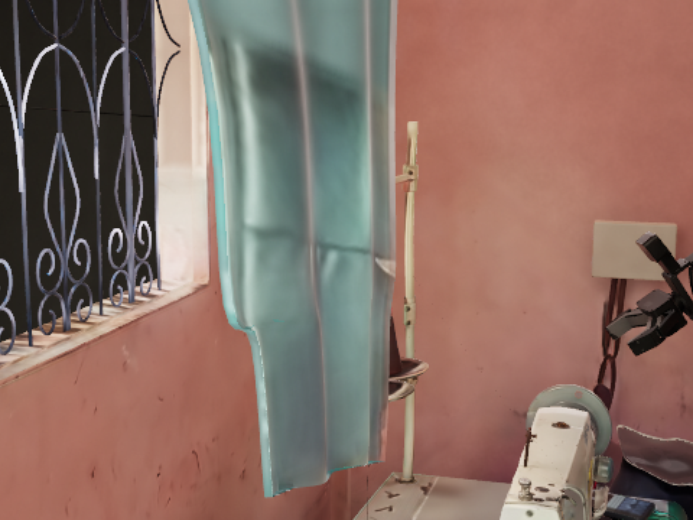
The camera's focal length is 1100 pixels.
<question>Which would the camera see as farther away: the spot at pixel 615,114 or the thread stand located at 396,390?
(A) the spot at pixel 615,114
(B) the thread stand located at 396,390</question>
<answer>A</answer>
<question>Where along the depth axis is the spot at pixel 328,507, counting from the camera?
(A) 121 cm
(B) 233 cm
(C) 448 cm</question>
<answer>B</answer>
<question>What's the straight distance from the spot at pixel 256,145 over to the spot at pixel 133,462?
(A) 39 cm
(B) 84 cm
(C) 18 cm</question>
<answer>B</answer>
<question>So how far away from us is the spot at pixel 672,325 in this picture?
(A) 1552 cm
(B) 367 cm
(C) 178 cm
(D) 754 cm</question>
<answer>C</answer>
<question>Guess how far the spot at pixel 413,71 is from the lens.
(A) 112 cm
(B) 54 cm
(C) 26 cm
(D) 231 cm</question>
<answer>D</answer>
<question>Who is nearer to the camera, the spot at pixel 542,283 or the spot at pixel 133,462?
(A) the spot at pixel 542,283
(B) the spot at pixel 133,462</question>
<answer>B</answer>
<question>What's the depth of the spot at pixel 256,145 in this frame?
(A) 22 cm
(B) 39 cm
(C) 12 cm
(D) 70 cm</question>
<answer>D</answer>
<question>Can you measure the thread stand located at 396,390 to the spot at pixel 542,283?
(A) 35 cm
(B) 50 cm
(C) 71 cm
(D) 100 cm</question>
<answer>C</answer>
